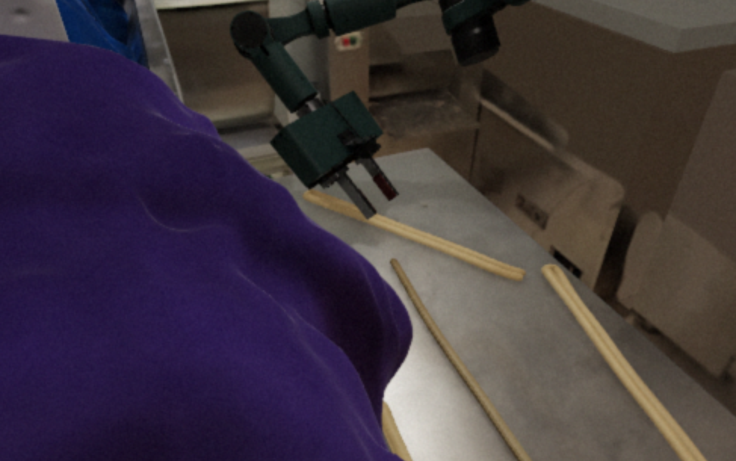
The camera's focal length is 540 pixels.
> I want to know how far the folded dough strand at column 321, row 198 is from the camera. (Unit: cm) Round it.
Roughly 80cm.
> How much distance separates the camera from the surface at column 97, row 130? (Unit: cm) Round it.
Roughly 12cm.
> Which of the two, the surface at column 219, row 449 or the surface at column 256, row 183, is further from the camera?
The surface at column 256, row 183.
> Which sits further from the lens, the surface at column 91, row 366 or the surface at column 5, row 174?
The surface at column 5, row 174.
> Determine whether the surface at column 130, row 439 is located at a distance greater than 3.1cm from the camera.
Yes.
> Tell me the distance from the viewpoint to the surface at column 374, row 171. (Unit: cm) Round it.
Roughly 76cm.
